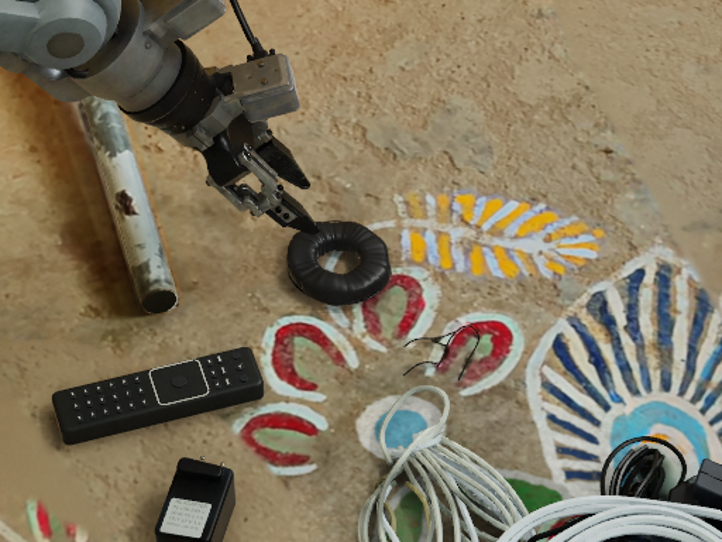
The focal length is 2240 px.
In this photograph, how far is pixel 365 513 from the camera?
163.5 centimetres

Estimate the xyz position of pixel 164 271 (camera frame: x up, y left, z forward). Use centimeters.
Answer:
(-0.1, 15.6, 178.3)

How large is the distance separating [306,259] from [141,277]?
0.133 m

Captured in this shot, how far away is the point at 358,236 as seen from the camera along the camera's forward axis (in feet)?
5.947

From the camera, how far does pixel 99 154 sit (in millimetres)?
1878

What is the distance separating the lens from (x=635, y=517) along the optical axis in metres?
1.543

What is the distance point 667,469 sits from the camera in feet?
5.404

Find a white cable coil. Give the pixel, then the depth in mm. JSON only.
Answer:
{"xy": [653, 514], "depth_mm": 1549}

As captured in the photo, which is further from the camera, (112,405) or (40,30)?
(112,405)

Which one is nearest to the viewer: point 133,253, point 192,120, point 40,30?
point 40,30

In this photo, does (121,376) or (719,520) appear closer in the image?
(719,520)

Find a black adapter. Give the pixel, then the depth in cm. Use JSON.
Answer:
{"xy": [207, 517], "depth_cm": 160.1}

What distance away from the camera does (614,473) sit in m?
1.627

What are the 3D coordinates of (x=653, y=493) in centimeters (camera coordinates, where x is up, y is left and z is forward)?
(-16.1, -21.2, 162.1)

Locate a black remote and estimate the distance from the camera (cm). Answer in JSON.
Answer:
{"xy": [182, 398], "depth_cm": 170.2}

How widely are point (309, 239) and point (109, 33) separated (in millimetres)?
286

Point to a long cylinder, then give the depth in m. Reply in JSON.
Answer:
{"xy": [124, 178], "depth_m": 1.845}

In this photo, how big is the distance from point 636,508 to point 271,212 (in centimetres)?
38.7

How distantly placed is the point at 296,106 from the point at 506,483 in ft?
1.062

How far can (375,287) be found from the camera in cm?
178.5

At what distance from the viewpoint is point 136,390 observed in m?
1.709
